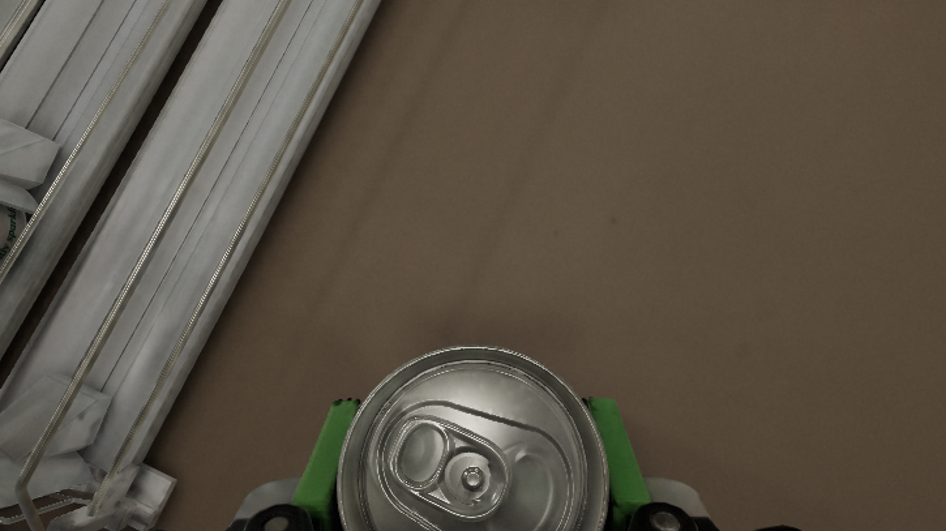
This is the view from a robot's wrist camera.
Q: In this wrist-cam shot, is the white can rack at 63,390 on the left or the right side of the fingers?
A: Left.
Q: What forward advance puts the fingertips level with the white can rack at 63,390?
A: 2.7 in.
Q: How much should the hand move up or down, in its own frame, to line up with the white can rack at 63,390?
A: 1.3 in down.
